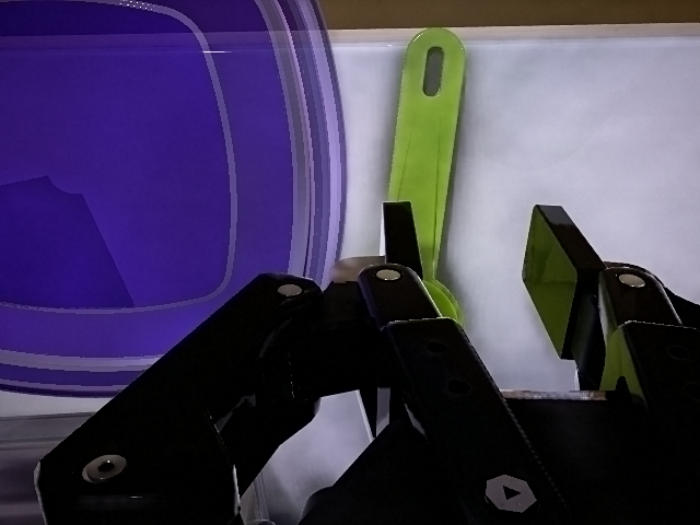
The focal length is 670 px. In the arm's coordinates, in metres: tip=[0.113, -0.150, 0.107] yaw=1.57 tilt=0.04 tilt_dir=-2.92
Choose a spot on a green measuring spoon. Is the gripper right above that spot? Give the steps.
Green measuring spoon: at (432, 151)
Spot straight below the gripper: (444, 182)
Gap right in the picture ≈ -0.004 m
Gap up in the picture ≈ 0.009 m
Picture right, in the arm's axes = (cos(yaw), sin(yaw)) = (cos(1.57), sin(1.57)) = (0.001, 1.000)
Picture up, in the arm's axes = (-sin(yaw), cos(yaw)) = (-1.000, 0.001)
Move = gap right · picture right + gap up · picture up = -0.004 · (0.001, 1.000) + 0.009 · (-1.000, 0.001) = (-0.009, -0.004) m
Target = tip + move = (0.113, -0.150) + (-0.009, -0.004) = (0.104, -0.154) m
Length of the move = √((-0.009)² + (-0.004)²) = 0.010 m
Lined up (within 0.02 m)? 0.010 < 0.02, so yes
